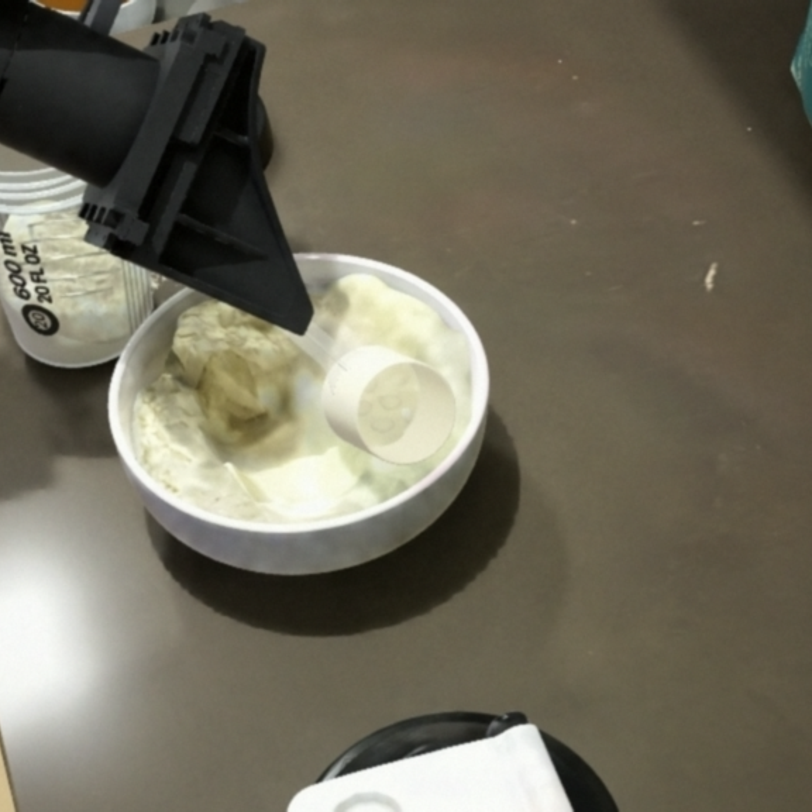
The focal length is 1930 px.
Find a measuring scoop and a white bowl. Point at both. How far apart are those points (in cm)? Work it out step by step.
Measuring scoop: at (391, 391), depth ≈ 79.1 cm
White bowl: at (450, 475), depth ≈ 80.0 cm
Gap across the image ≈ 4.3 cm
Depth gap = 80.0 − 79.1 = 0.9 cm
Distance = √(gap across the image² + depth gap²) = √(4.3² + 0.9²) = 4.4 cm
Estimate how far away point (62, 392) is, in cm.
93.3
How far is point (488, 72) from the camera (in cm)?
107.8
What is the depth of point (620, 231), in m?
0.985
